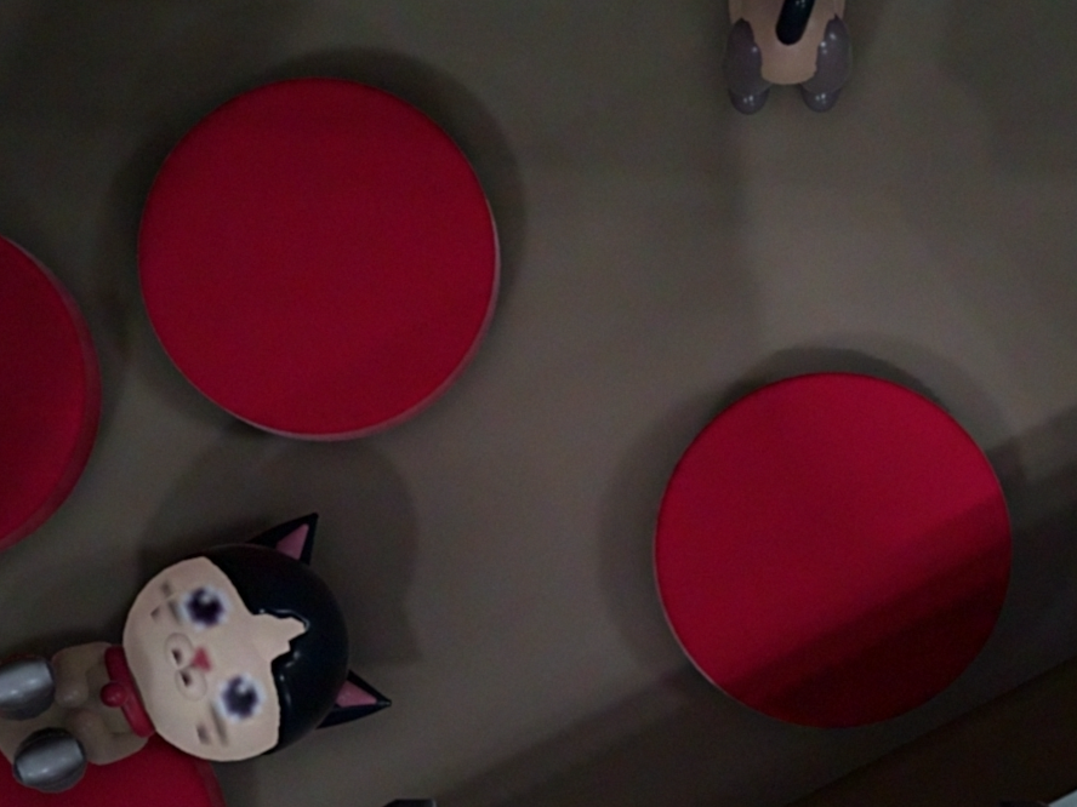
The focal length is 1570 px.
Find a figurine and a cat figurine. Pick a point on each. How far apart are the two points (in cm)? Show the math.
Figurine: pixel (180, 670), depth ≈ 17.9 cm
Cat figurine: pixel (780, 26), depth ≈ 18.3 cm
Difference across the image ≈ 10.2 cm
Depth difference = 18.3 - 17.9 = 0.4 cm
Distance = √(difference across the image² + depth difference²) = √(10.2² + 0.4²) = 10.2 cm
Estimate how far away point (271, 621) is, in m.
0.18
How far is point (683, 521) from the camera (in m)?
0.20
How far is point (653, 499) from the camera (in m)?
0.20
